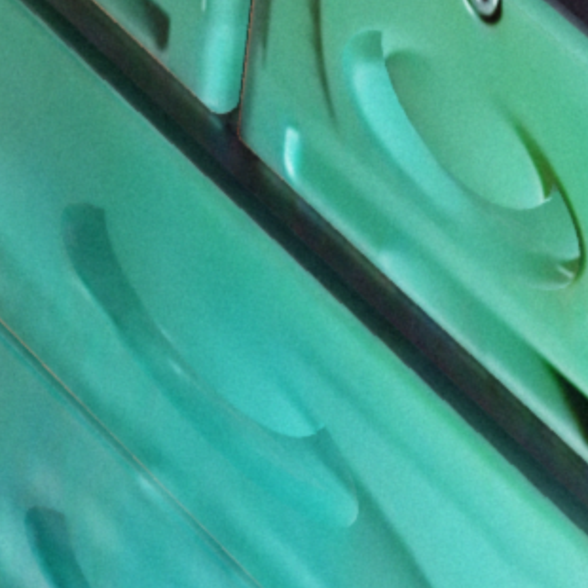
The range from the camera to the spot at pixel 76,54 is 204cm.
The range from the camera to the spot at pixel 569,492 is 185cm.
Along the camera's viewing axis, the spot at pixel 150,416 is 209cm out.
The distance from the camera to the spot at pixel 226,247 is 199cm.
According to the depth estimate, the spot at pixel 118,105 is 202cm from the camera.
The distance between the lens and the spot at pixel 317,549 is 201cm.
